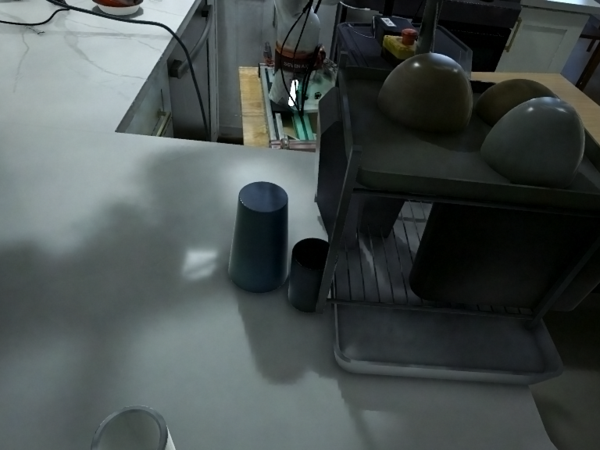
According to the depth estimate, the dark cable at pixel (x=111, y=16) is 1.139 meters from the camera.
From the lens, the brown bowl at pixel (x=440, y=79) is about 0.479 meters away.
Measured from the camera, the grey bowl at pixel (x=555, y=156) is 0.419 meters away.
